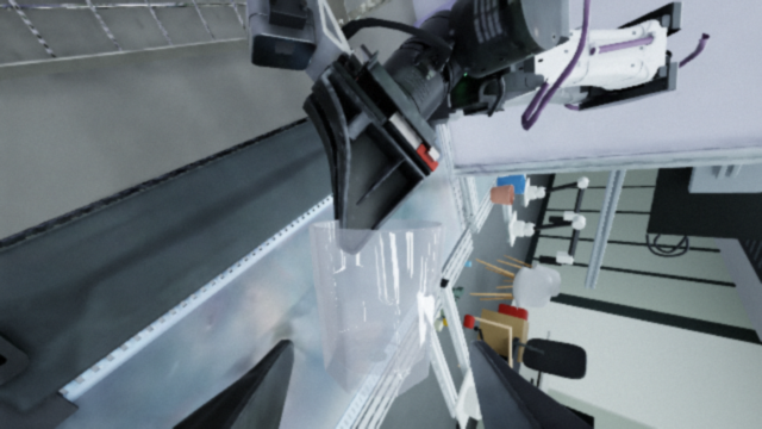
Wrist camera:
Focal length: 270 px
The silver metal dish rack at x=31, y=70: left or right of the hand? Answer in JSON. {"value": "left"}
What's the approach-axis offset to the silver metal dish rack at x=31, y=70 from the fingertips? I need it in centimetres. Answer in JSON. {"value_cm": 3.8}
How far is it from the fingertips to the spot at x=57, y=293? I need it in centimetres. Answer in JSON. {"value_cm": 27.7}
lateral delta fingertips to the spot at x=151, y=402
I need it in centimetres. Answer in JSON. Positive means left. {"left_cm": 23.4}
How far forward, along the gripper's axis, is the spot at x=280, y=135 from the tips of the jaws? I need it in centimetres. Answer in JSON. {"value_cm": 23.8}
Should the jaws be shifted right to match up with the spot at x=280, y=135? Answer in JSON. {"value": false}
